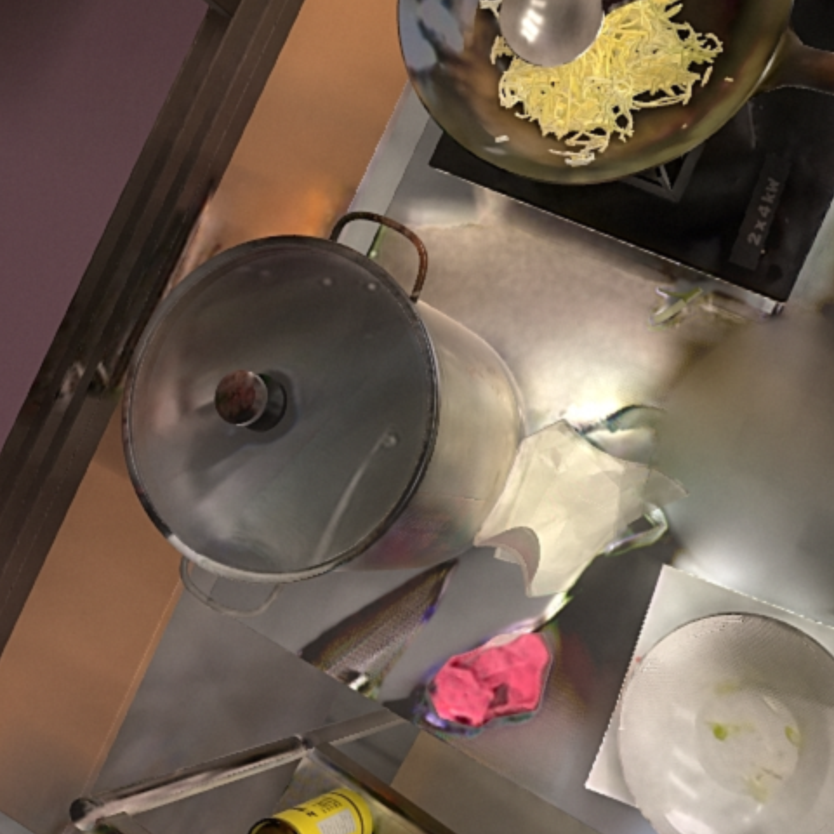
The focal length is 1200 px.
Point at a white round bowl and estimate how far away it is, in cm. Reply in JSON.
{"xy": [723, 694], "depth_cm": 121.1}
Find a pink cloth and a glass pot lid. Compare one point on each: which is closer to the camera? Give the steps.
Pink cloth: pixel (483, 681), depth ≈ 129.3 cm
Glass pot lid: pixel (317, 456), depth ≈ 102.8 cm
Depths: 102.8 < 129.3
Closer: glass pot lid
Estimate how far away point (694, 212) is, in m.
1.21
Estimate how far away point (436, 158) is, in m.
1.31
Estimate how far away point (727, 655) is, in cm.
120.3
